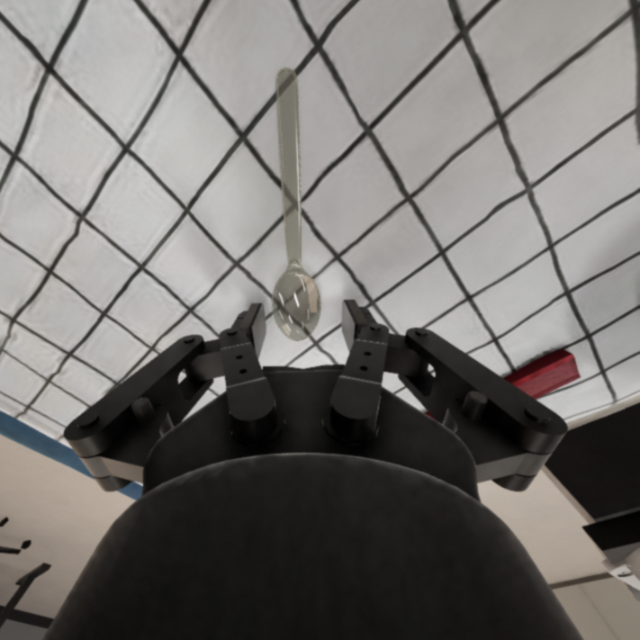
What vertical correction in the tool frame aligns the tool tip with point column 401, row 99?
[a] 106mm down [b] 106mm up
b
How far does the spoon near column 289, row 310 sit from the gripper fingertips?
13mm
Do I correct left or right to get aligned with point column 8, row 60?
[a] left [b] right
a
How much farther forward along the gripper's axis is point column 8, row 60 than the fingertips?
9mm
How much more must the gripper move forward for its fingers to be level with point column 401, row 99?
9mm
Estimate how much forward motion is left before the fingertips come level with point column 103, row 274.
10mm
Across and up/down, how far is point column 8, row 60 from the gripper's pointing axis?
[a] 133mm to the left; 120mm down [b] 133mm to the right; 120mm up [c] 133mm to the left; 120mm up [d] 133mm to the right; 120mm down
c
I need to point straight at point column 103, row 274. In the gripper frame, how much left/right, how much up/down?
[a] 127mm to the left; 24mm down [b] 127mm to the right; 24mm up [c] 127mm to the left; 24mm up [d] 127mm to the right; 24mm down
c
